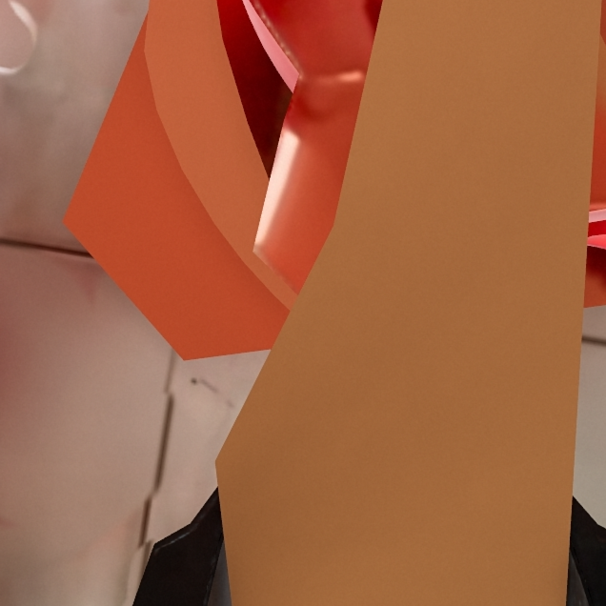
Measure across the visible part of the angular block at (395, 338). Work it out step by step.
True size ≈ 5.2 cm
Opposite edges: (279, 332), (581, 350)
Apparent size = √((581 − 279)² + (350 − 332)²) = 303 px
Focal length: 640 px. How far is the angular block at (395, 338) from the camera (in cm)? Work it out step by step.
Depth = focal length × true size / apparent size = 640 × 5.2 / 303 = 11.0 cm
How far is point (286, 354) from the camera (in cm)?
11.0
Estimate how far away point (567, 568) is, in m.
0.112
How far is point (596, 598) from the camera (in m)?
0.103
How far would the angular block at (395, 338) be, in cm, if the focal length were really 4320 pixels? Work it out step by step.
Depth = focal length × true size / apparent size = 4320 × 5.2 / 303 = 74.1 cm
